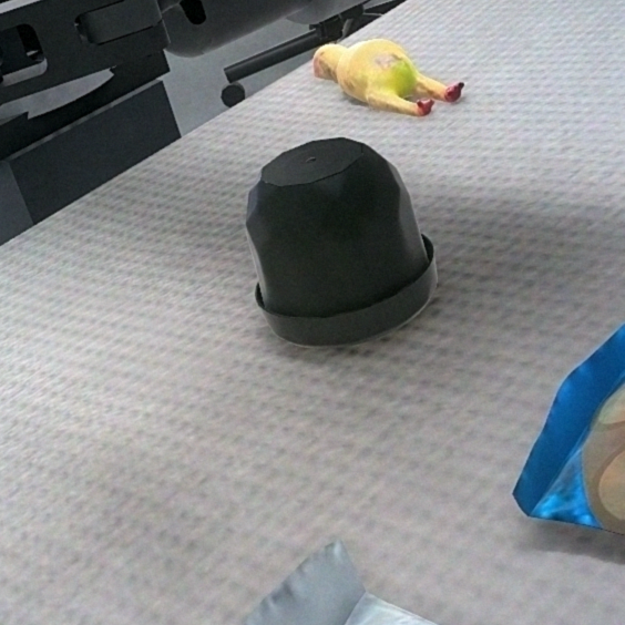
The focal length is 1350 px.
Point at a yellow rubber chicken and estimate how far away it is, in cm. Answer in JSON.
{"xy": [388, 70], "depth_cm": 81.0}
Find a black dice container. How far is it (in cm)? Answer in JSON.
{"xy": [361, 329], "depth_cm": 57.1}
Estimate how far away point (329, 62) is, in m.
0.882
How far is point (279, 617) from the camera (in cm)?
40.4
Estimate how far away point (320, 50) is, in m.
0.897
